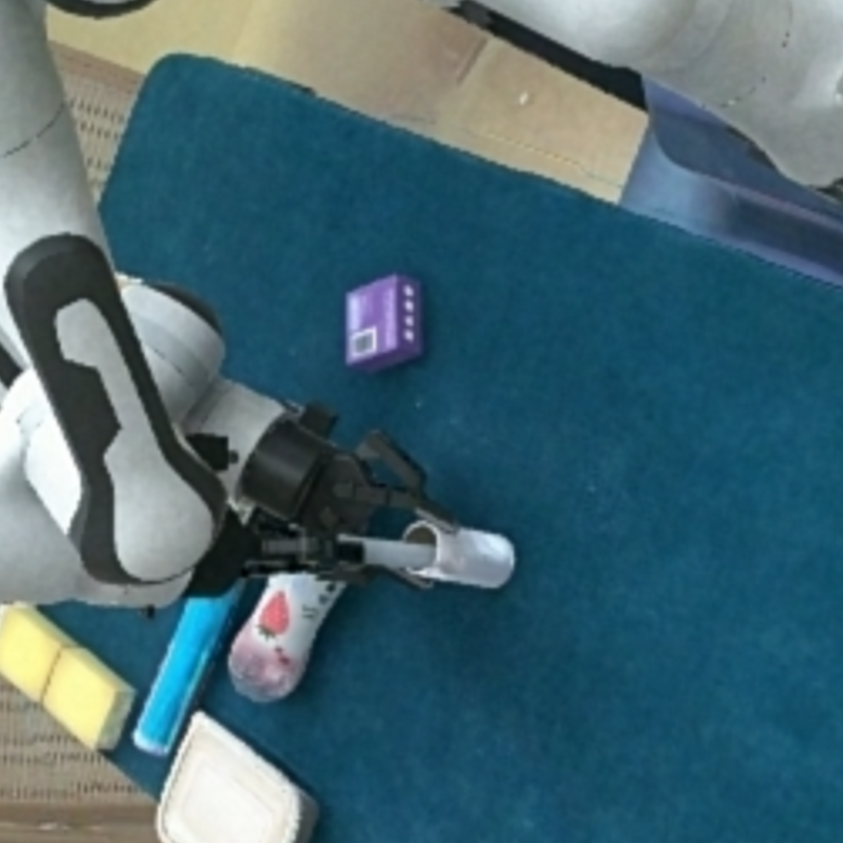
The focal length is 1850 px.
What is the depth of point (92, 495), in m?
1.126
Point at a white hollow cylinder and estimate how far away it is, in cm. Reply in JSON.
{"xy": [481, 562], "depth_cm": 156.5}
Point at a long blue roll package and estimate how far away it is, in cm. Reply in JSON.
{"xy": [176, 686], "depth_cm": 180.0}
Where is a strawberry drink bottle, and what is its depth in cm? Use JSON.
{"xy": [283, 653], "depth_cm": 169.5}
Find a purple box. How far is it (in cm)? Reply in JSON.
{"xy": [367, 317], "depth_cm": 171.7}
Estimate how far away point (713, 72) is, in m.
1.279
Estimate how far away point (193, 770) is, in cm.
175.5
